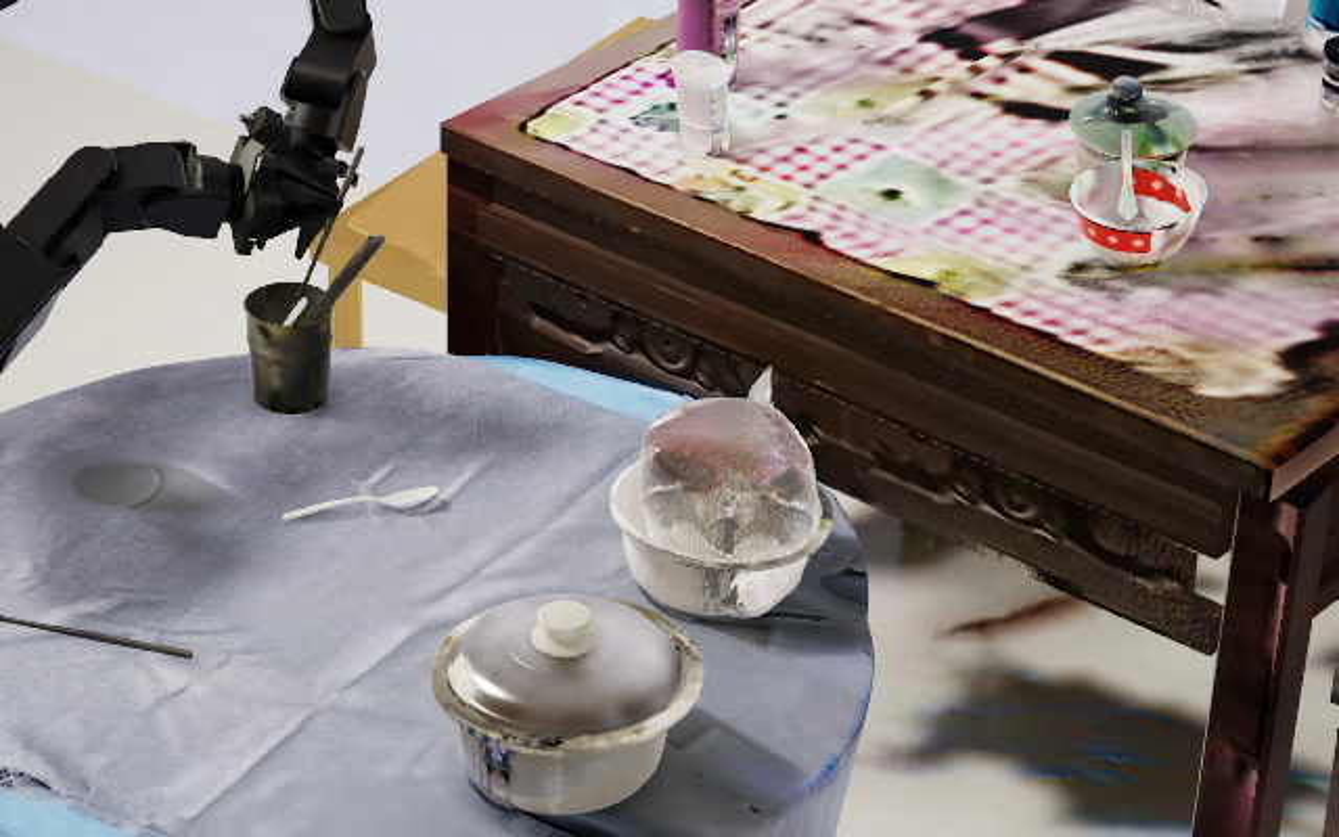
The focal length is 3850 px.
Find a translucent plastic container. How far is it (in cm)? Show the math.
Position in the image: (704, 84)
Edge pixels: (700, 52), (700, 154)
Span in the image = 154 - 52 = 102 px
Physical span ≈ 10.0 cm
Depth = focal length * physical span / span in the image = 3850 * 10.0 / 102 = 377.5 cm
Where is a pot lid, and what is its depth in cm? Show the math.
Position in the image: (557, 664)
Edge pixels: (446, 665), (681, 665)
Span in the image = 681 - 446 = 235 px
Physical span ≈ 19.7 cm
Depth = focal length * physical span / span in the image = 3850 * 19.7 / 235 = 322.7 cm
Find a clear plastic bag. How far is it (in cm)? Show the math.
Position in the image: (745, 471)
Edge pixels: (646, 516), (807, 449)
Span in the image = sqrt((807 - 646)^2 + (516 - 449)^2) = 174 px
Physical span ≈ 15.6 cm
Depth = focal length * physical span / span in the image = 3850 * 15.6 / 174 = 345.2 cm
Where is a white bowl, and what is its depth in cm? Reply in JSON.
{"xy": [681, 584], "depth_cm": 344.6}
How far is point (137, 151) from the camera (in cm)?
358.3
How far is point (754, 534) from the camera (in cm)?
340.6
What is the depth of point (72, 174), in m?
3.542
